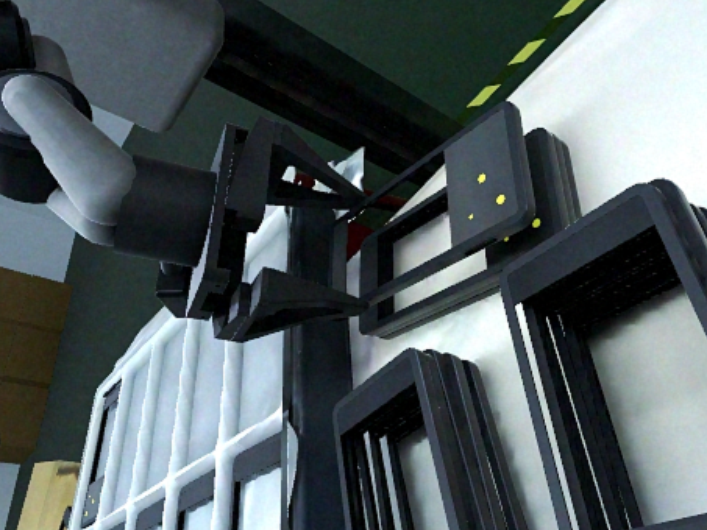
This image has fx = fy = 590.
- Which is nearer to us in this shot, the white compartment tray at (227, 449) or pixel (559, 431)? Answer in a sentence.
- Pixel (559, 431) sits closer.
- distance pixel (22, 123) and the white compartment tray at (227, 449)
Answer in a sentence.
- It's about 26.7 cm.
- Camera distance of pixel (22, 123)? Tell me briefly.
- 29.3 cm, roughly.
- Please compute the straight-line distance between pixel (217, 471) and pixel (559, 431). Tell me briefly.
- ~30.3 cm
- What's the z-distance of pixel (124, 167) from the camera? Tell me briefly.
- Close to 30.5 cm.
- So how far away from us is pixel (217, 471) in this picture? Answer in a sentence.
- It's about 44.5 cm away.
- Work out how far pixel (664, 329) is from the camera's viewpoint. Tell me briefly.
- Maybe 24.9 cm.
